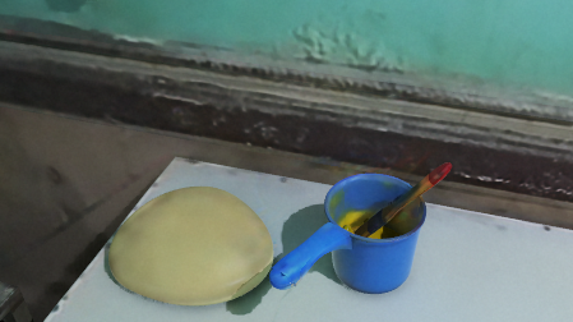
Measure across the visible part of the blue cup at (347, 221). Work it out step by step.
Real span ≈ 16.1 cm
Edge pixels: (345, 286), (350, 176)
Apparent span = √((350 - 345)² + (286 - 176)²) = 110 px
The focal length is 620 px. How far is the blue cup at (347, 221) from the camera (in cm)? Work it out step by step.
Distance = focal length × real span / apparent span = 620 × 16.1 / 110 = 90.7 cm
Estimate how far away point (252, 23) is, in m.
1.003
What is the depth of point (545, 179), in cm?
99.5
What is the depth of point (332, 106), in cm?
104.9
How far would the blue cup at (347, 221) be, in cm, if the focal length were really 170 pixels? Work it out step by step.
Distance = focal length × real span / apparent span = 170 × 16.1 / 110 = 24.9 cm
